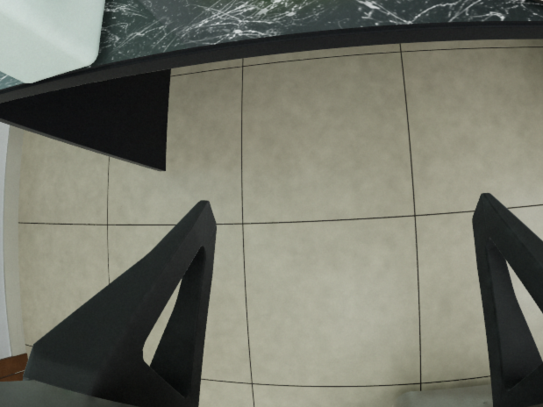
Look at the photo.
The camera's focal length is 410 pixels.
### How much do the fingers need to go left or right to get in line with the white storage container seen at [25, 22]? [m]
Maybe 0.25 m to the left.

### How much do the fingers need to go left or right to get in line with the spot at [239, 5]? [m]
Maybe 0.09 m to the left.

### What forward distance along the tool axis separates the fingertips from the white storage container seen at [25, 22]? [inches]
Estimated 7 in.

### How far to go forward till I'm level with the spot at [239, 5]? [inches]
Close to 10 in.

